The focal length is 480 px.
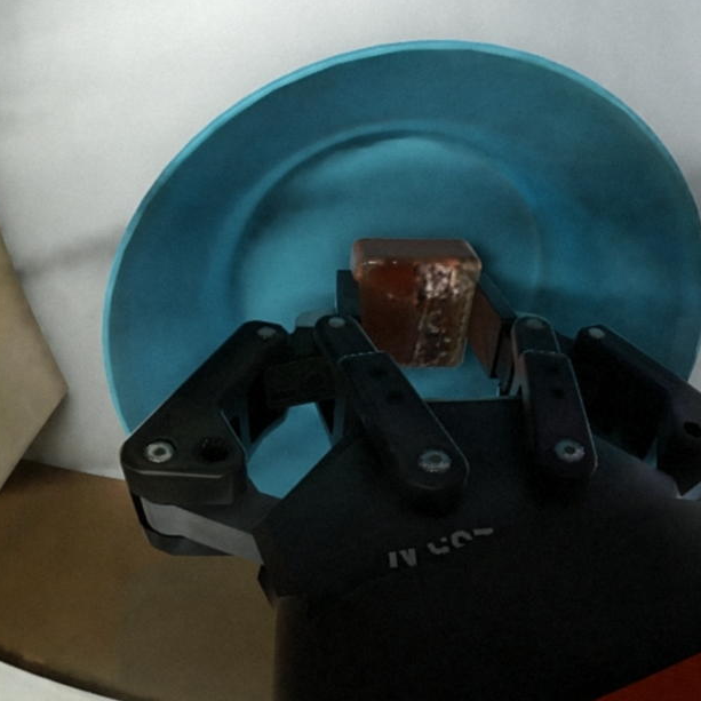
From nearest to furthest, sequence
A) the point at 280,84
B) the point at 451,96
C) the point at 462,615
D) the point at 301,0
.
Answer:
1. the point at 462,615
2. the point at 280,84
3. the point at 451,96
4. the point at 301,0

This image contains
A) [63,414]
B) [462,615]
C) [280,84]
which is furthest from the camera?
[63,414]

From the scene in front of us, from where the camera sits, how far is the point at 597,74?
0.460 feet

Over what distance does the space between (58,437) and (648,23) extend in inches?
13.13

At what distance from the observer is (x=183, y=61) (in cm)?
13.3

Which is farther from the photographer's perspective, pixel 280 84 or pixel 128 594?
pixel 128 594

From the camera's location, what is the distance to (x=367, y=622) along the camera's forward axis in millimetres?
47

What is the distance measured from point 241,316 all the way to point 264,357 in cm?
7.1

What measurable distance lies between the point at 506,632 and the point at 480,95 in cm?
10.9

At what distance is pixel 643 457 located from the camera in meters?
0.110

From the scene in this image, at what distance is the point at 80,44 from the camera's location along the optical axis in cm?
12.5

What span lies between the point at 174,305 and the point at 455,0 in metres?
0.135

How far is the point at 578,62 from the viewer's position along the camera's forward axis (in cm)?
13.8

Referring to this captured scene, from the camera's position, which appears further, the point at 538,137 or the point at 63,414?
the point at 63,414

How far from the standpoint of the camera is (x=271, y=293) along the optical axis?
177mm

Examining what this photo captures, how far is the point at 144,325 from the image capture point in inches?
4.94

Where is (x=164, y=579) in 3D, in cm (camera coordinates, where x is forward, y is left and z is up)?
(19.0, 8.0, -10.6)

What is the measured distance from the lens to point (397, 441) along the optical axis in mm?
83

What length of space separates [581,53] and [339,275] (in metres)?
0.121

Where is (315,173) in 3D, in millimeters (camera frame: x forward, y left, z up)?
(154, 12, 59)

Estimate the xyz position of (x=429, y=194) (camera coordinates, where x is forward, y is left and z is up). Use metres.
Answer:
(0.159, -0.028, 0.053)

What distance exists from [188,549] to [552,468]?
7.1 cm

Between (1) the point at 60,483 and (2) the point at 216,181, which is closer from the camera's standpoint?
(2) the point at 216,181
